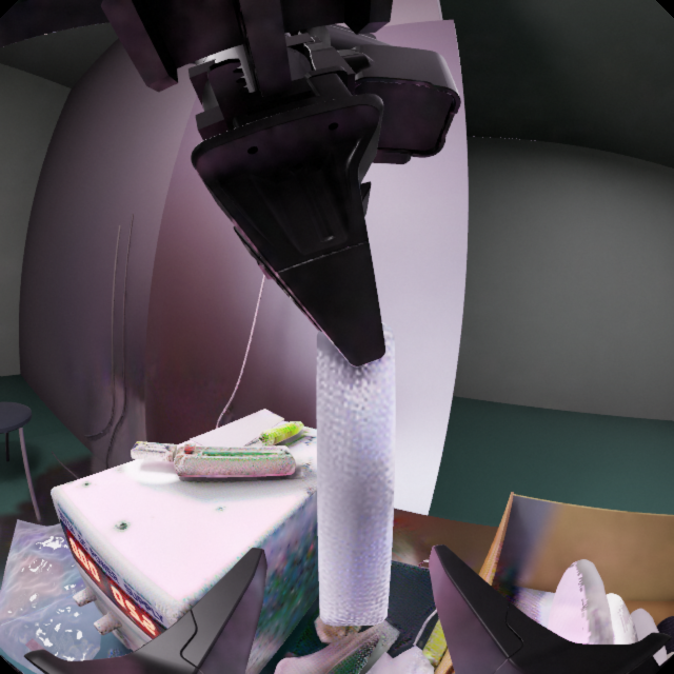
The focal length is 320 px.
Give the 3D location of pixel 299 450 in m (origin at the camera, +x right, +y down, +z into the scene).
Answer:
(-0.031, 0.094, 0.254)

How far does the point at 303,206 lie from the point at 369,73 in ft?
0.219

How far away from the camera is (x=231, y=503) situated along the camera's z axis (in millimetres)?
163

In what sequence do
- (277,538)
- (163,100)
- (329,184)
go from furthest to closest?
1. (163,100)
2. (277,538)
3. (329,184)

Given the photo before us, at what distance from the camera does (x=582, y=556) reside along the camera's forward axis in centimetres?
19.0

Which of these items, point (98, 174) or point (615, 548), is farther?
point (98, 174)

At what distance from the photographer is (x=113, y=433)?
1039 mm

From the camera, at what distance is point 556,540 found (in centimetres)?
20.9

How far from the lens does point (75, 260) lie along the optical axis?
121.0 centimetres

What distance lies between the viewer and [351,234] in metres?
0.089

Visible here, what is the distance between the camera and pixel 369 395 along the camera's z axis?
98mm

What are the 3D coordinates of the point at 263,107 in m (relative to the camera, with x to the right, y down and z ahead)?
(-0.021, -0.065, 0.073)

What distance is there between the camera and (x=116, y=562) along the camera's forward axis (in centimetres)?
9.4

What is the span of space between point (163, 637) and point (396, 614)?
0.268 metres

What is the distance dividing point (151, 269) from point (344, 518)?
1.051 metres

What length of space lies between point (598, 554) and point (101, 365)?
1524 mm

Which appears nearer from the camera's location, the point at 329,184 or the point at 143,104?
the point at 329,184

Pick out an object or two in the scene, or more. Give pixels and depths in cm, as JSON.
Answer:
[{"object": "white rectangular bar", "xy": [353, 595], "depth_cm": 8.6}]
